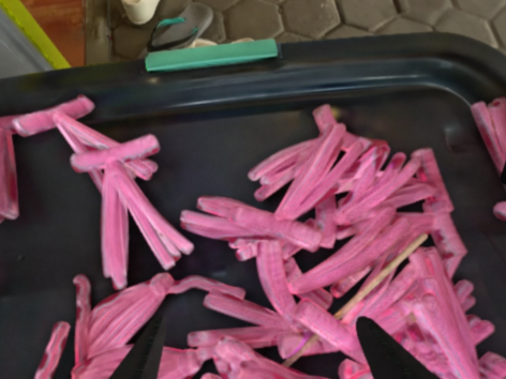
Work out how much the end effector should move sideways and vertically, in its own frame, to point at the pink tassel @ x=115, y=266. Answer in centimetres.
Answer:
8.2 cm to the left, 3.3 cm down
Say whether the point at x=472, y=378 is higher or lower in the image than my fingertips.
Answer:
lower
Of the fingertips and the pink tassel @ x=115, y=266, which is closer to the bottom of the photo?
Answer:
the fingertips
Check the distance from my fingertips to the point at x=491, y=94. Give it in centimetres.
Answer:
26.8 cm
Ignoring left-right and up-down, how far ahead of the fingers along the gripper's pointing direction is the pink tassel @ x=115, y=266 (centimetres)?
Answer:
7.1 cm
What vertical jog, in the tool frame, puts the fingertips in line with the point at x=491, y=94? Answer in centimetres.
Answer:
5.9 cm up
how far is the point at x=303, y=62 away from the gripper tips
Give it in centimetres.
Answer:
20.9 cm
